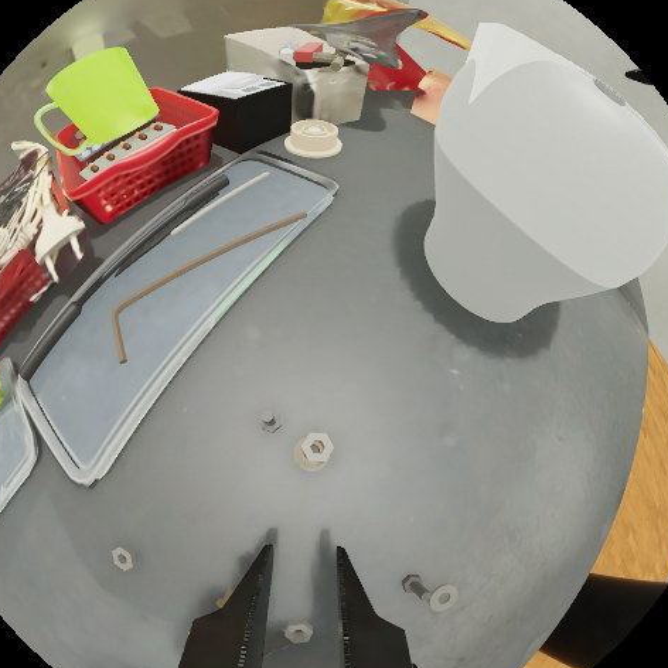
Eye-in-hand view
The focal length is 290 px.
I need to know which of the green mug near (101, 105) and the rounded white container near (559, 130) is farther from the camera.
the green mug
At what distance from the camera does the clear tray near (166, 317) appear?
137 millimetres
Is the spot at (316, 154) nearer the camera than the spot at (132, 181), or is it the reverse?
the spot at (132, 181)
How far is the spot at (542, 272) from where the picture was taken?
99 millimetres
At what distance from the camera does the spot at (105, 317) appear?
132 millimetres
